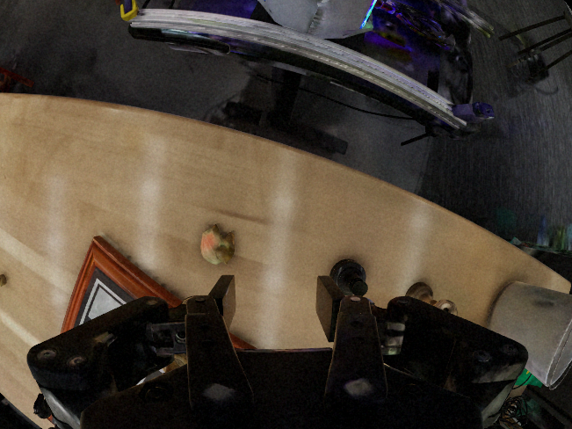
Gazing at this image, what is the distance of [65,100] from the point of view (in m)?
0.18

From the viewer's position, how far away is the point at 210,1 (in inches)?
11.94

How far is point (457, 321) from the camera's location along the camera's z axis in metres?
0.07

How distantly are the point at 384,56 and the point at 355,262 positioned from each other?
329 mm

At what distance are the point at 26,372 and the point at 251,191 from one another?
457 mm

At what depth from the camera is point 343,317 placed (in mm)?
68

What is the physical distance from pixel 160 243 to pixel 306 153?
0.475 ft

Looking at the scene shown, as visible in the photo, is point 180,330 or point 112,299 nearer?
point 180,330

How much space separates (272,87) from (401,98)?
1.532 feet

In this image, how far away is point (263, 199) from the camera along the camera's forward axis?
20.4cm

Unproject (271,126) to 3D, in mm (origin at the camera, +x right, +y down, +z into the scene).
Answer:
(-66, -411, 1135)

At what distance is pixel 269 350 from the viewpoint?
0.211 ft

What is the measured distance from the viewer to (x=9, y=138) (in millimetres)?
173

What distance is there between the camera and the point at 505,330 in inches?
7.53

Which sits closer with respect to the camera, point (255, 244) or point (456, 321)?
point (456, 321)

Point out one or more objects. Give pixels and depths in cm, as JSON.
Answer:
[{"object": "light grey cup", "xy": [530, 324], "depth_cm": 15.9}]

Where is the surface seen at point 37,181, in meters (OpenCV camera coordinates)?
(-0.272, -0.040, 0.182)

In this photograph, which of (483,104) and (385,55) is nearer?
(483,104)
